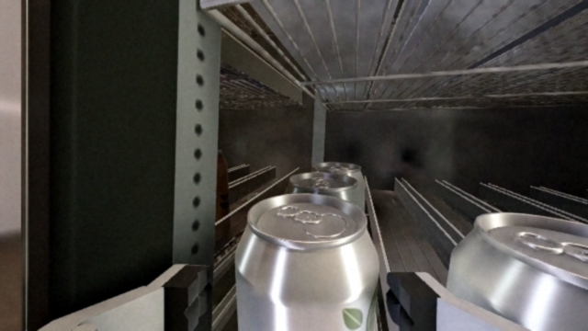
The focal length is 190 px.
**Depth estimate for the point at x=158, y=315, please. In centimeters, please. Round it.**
6 centimeters

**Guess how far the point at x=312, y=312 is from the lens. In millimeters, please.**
62 millimeters

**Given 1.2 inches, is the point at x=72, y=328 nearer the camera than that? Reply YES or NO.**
NO

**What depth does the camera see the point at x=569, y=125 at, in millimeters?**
480 millimeters

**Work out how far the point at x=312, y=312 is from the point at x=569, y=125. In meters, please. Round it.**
0.81 meters

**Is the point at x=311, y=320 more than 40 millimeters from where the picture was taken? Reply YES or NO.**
YES

